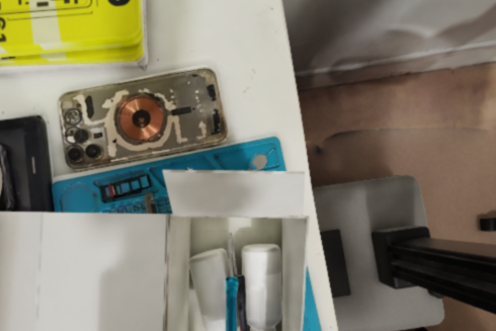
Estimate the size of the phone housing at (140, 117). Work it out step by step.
True size ≈ 16.0 cm
Endpoints: (61, 132), (221, 102)
Apparent size = sqrt((221 - 61)^2 + (132 - 102)^2) = 163 px
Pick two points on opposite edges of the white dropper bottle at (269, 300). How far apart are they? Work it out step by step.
True size ≈ 3.1 cm
Endpoints: (246, 301), (282, 300)
Apparent size = sqrt((282 - 246)^2 + (301 - 300)^2) = 36 px
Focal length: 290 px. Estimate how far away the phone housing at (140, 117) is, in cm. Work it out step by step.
Depth = focal length * true size / apparent size = 290 * 16.0 / 163 = 28.5 cm
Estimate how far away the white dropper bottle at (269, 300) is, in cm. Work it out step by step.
Depth = focal length * true size / apparent size = 290 * 3.1 / 36 = 25.0 cm
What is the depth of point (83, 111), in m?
0.285
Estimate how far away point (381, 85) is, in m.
1.110
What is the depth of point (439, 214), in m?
1.075
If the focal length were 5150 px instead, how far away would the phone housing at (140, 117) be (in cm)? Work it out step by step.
Depth = focal length * true size / apparent size = 5150 * 16.0 / 163 = 505.5 cm
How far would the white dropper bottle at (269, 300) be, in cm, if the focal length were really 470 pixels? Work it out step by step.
Depth = focal length * true size / apparent size = 470 * 3.1 / 36 = 40.5 cm
